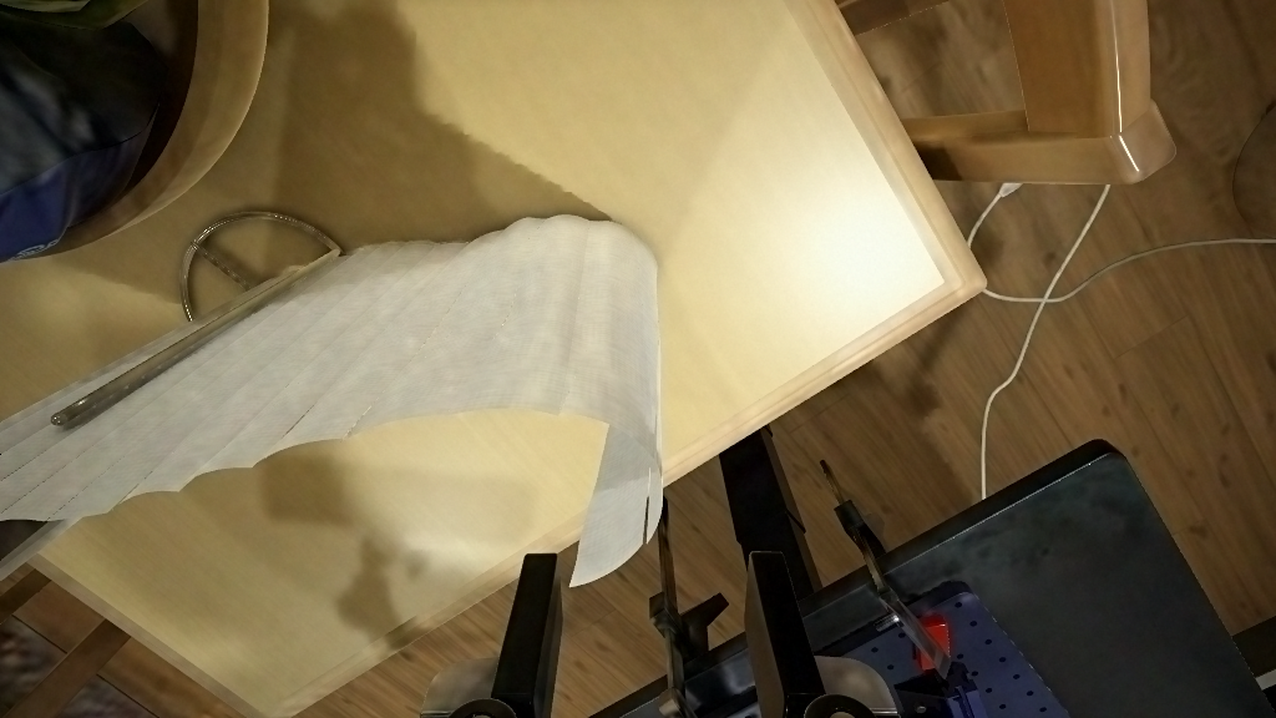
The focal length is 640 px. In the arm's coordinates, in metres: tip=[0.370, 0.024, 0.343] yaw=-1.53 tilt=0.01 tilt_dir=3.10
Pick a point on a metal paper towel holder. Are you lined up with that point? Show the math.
Metal paper towel holder: pixel (152, 362)
Going straight down, the gripper lands at: (643, 248)
Gap right in the picture ≈ -0.203 m
Gap up in the picture ≈ -0.004 m
Picture right, in the arm's axes = (cos(yaw), sin(yaw)) = (cos(-1.53), sin(-1.53)) = (0.041, -0.999)
Picture up, in the arm's axes = (-sin(yaw), cos(yaw)) = (0.999, 0.041)
Move = gap right × picture right + gap up × picture up = -0.203 × (0.041, -0.999) + (-0.004) × (0.999, 0.041) = (-0.012, 0.203) m
Goal = tip + move = (0.370, 0.024) + (-0.012, 0.203) = (0.358, 0.227) m
Length of the move = √((-0.012)² + 0.203²) = 0.203 m
Lined up (within 0.02 m)? 0.203 ≥ 0.02, so no
